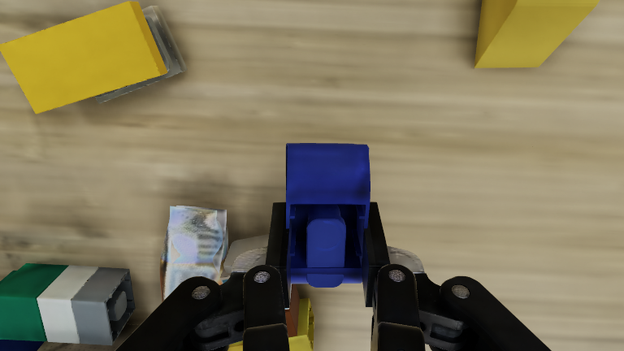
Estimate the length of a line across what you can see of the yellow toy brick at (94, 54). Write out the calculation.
True span ≈ 6.5 cm
Endpoints: (17, 80), (152, 35)
Apparent span = √((152 - 17)² + (80 - 35)²) = 142 px
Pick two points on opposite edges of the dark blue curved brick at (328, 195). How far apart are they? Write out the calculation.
True span ≈ 5.7 cm
Endpoints: (328, 143), (328, 287)
Apparent span = 287 - 143 = 144 px
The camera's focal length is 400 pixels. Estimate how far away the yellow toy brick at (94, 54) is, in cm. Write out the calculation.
Depth = focal length × true span / apparent span = 400 × 6.5 / 142 = 18.3 cm
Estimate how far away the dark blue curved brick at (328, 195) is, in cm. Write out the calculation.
Depth = focal length × true span / apparent span = 400 × 5.7 / 144 = 15.8 cm
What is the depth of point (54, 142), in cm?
22.1
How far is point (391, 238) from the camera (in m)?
0.240
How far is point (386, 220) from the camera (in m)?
0.236
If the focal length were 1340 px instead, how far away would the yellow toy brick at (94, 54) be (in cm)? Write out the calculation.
Depth = focal length × true span / apparent span = 1340 × 6.5 / 142 = 61.3 cm
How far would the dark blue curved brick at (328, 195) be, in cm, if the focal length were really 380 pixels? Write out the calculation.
Depth = focal length × true span / apparent span = 380 × 5.7 / 144 = 15.0 cm
